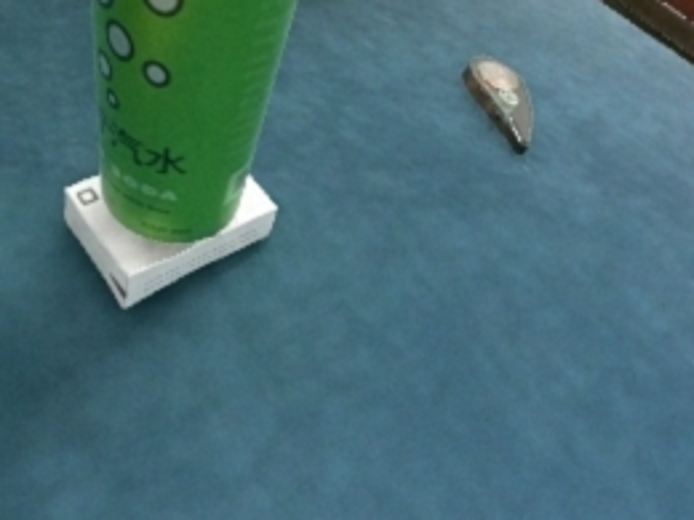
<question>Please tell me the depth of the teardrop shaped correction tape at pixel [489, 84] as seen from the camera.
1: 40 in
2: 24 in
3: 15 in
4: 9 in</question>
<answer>3: 15 in</answer>
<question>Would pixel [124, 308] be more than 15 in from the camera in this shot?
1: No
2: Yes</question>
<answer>1: No</answer>
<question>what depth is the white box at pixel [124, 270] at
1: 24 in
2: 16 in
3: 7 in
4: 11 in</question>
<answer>3: 7 in</answer>
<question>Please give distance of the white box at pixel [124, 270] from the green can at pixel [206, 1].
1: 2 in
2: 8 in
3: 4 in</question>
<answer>3: 4 in</answer>
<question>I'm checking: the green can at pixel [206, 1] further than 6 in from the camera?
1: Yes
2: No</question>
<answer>2: No</answer>
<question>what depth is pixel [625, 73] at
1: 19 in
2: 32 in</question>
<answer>1: 19 in</answer>
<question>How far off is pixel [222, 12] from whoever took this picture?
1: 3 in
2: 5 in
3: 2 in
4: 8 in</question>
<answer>2: 5 in</answer>
